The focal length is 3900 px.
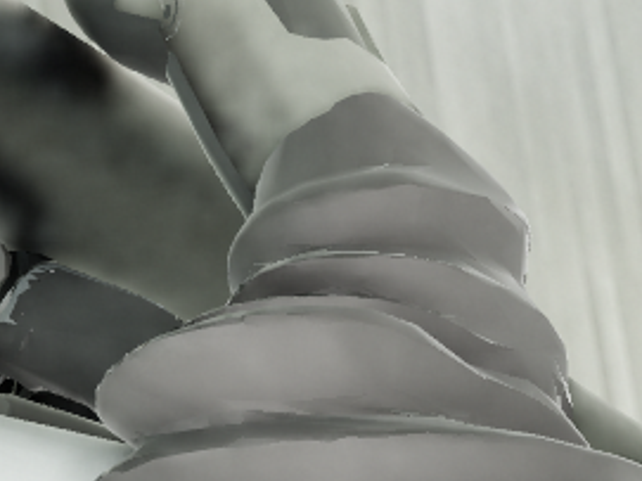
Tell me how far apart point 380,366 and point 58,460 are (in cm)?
2.9

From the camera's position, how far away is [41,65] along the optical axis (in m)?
0.36

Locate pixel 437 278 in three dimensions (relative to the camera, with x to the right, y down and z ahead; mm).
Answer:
(10, 3, 330)

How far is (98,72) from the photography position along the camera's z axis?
373 mm

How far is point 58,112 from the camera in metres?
0.36

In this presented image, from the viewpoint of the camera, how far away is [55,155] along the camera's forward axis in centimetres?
36.5

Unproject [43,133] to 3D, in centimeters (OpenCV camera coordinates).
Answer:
(-2.6, -1.0, 36.2)

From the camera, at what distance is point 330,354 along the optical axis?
12.48 inches

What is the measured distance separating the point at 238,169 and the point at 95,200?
0.03 m

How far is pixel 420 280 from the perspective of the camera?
1.078ft

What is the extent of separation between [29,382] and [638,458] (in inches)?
6.73

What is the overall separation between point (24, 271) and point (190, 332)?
6.7cm

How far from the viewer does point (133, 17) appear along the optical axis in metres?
0.37

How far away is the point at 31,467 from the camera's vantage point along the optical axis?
32.7 centimetres

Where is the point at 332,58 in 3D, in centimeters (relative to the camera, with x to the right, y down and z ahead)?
(0.1, -1.7, 35.3)

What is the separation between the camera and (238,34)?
355 millimetres
